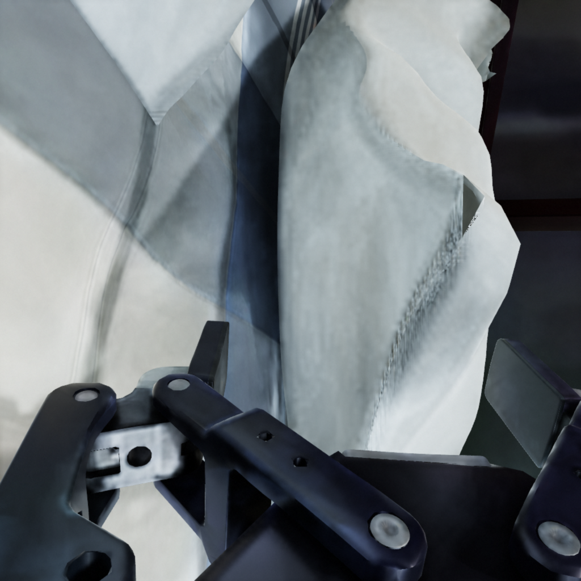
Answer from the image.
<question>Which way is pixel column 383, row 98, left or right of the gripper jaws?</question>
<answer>right</answer>
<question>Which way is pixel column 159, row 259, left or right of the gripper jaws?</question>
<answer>left</answer>
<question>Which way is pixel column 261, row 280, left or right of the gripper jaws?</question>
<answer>left</answer>
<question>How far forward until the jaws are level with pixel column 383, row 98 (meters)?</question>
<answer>0.042 m</answer>
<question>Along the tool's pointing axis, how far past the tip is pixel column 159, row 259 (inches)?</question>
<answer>1.5 in</answer>
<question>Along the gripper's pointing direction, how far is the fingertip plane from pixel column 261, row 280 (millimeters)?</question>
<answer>112 mm</answer>
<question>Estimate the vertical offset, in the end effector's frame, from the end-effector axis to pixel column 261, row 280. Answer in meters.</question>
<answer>down: 0.017 m</answer>
